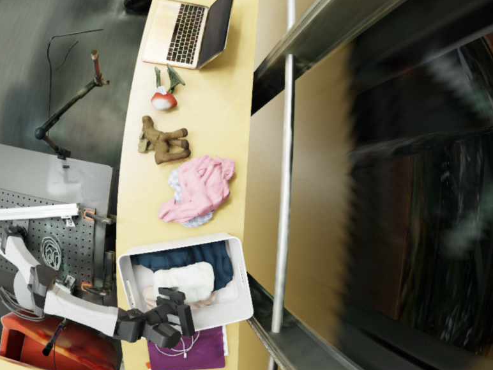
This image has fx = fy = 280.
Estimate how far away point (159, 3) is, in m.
0.99
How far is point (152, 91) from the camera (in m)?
0.96
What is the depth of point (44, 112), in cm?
142.5
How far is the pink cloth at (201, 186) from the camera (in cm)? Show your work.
True size ~ 24.9 cm
Opposite edges: (183, 222), (217, 155)
Size in pixels = sqrt((217 - 183)**2 + (222 - 155)**2) = 75 px
Distance = focal length * true size / size in pixels = 280 * 24.9 / 75 = 93.0 cm
